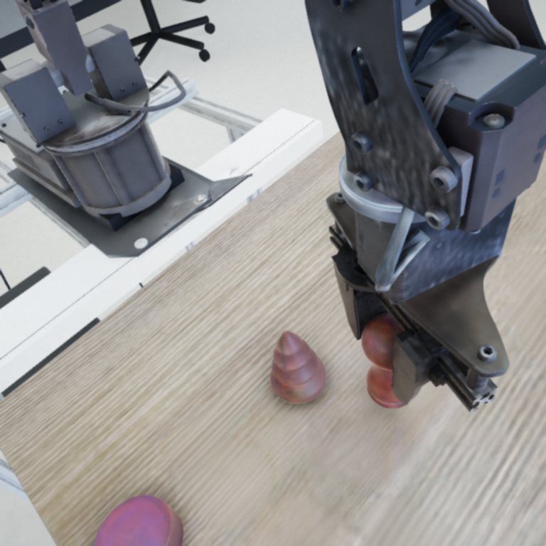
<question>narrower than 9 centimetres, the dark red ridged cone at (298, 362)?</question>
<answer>yep</answer>
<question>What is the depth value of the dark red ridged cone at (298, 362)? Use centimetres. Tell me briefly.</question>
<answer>25.8 centimetres.</answer>
